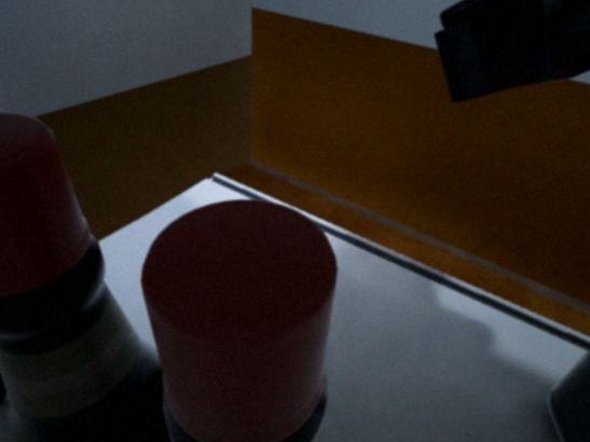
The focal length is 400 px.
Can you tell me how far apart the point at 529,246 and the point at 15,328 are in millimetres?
1816

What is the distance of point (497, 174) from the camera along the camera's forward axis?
153.0 centimetres

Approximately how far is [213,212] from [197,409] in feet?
0.102

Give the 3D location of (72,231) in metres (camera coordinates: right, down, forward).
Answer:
(-0.054, 0.002, 0.099)

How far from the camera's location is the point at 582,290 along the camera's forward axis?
156.3 cm

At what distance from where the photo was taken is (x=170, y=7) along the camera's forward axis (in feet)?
4.784

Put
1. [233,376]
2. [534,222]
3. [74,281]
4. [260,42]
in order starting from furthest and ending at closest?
[260,42]
[534,222]
[74,281]
[233,376]

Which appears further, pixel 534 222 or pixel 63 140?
pixel 534 222

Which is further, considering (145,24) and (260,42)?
(260,42)

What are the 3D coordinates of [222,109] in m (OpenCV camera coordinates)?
(-0.353, -0.550, 1.928)

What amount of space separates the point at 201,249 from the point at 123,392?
9.6cm

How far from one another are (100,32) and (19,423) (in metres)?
1.457

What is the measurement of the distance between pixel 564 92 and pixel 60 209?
1571 mm

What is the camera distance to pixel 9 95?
1153 millimetres

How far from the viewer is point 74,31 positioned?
4.014 feet

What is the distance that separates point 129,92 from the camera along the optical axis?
57.94 inches

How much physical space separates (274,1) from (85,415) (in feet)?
6.234

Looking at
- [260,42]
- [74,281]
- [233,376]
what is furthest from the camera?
[260,42]

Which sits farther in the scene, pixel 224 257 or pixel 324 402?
pixel 324 402

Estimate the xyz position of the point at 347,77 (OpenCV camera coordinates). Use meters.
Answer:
(0.230, -0.628, 1.693)

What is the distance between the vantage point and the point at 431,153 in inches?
64.74

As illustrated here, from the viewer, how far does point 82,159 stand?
1.430 metres

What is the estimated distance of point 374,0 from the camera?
4.837 ft
